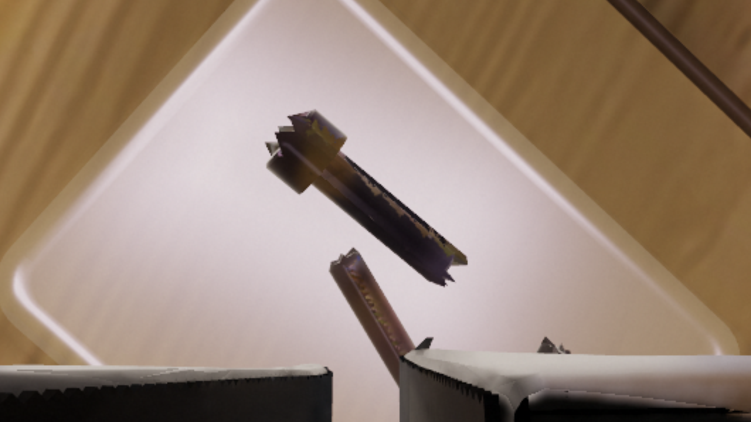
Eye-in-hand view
The lateral correction needed for the dark bolt at [302, 140] is to the left.
The vertical component of the dark bolt at [302, 140]'s offset from the gripper axis, in the wrist image, is 27 millimeters up.
For the fingertips to be even with the dark bolt at [302, 140], the arm must advance 30 millimeters.
